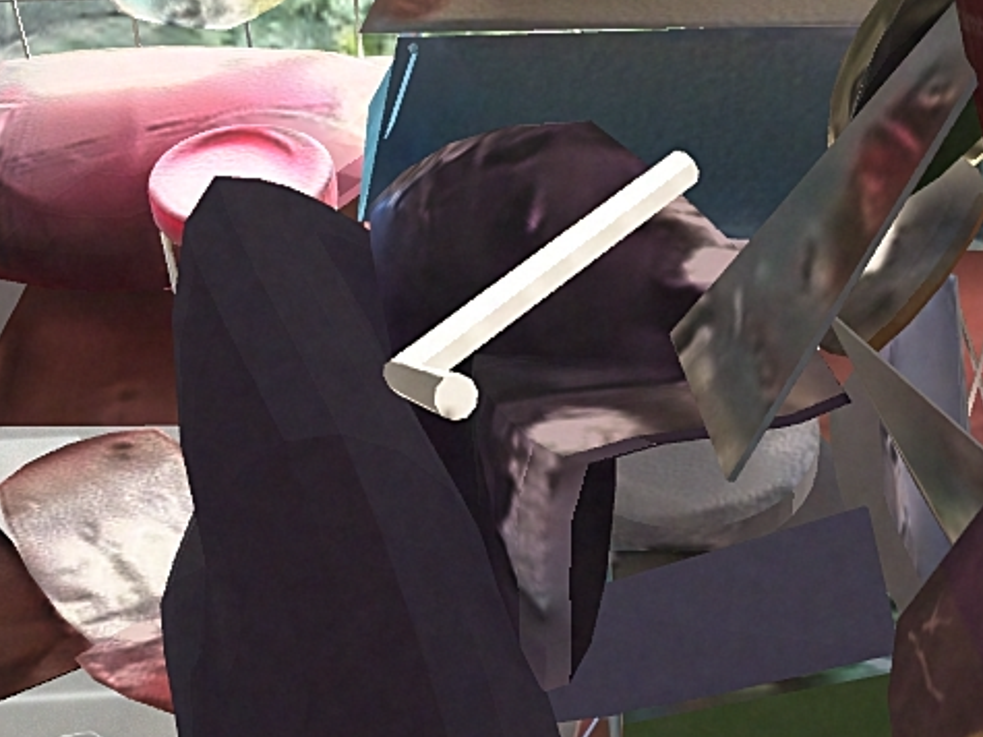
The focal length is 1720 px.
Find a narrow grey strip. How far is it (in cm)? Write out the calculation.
Position in the image: (785, 315)
Edge pixels: (699, 413), (945, 10)
Apparent size = sqrt((945 - 699)^2 + (413 - 10)^2) = 472 px
Actual size: about 8.3 cm
Depth = focal length * actual size / apparent size = 1720 * 8.3 / 472 = 30.2 cm
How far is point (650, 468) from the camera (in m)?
0.630
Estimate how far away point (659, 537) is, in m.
0.615
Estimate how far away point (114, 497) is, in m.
0.743
